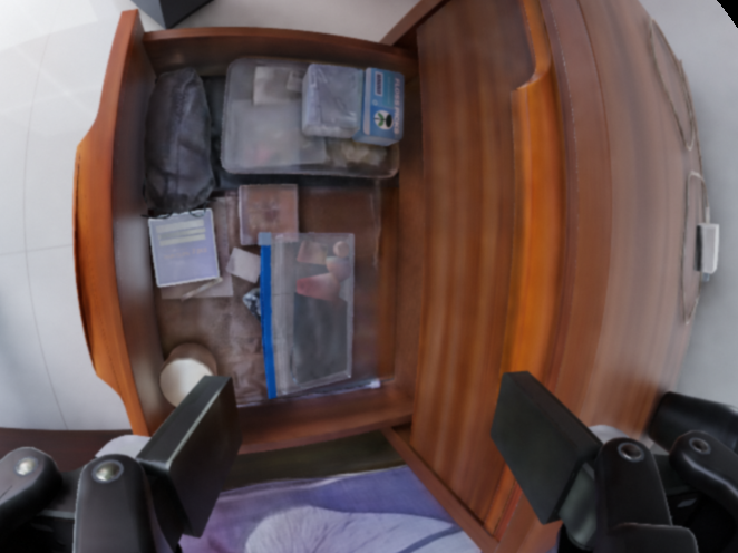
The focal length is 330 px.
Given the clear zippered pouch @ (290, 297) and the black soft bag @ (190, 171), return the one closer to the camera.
black soft bag
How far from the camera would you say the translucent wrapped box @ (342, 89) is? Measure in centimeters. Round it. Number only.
29
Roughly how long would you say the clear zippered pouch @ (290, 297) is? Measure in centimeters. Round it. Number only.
19
